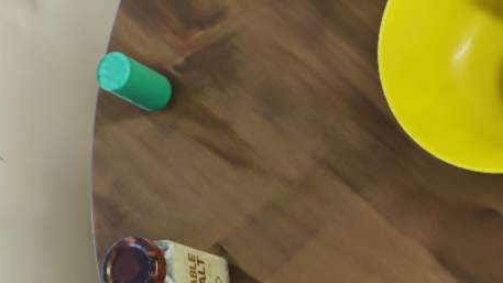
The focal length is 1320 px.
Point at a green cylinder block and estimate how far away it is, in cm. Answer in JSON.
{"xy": [132, 84], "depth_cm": 96.3}
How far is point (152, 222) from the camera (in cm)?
100.4
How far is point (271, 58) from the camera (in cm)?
96.9
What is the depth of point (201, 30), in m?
1.00
